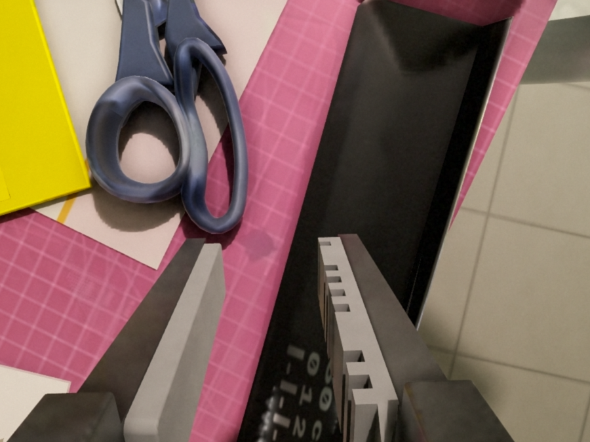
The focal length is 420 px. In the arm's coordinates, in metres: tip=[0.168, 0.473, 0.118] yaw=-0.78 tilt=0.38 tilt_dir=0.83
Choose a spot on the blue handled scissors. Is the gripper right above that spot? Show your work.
Blue handled scissors: pixel (136, 73)
Going straight down, the gripper lands at: (284, 254)
Offset right in the picture ≈ -0.056 m
Offset up in the picture ≈ 0.074 m
Picture right, in the arm's axes = (cos(yaw), sin(yaw)) = (cos(-0.78), sin(-0.78)) = (0.711, -0.703)
Picture up, in the arm's axes = (-sin(yaw), cos(yaw)) = (0.703, 0.711)
Move = offset right * picture right + offset up * picture up = -0.056 * (0.711, -0.703) + 0.074 * (0.703, 0.711) = (0.012, 0.092) m
Goal = tip + move = (0.168, 0.473) + (0.012, 0.092) = (0.180, 0.565) m
Length of the move = sqrt(0.012^2 + 0.092^2) = 0.093 m
Lined up (within 0.02 m)? 0.093 >= 0.02, so no
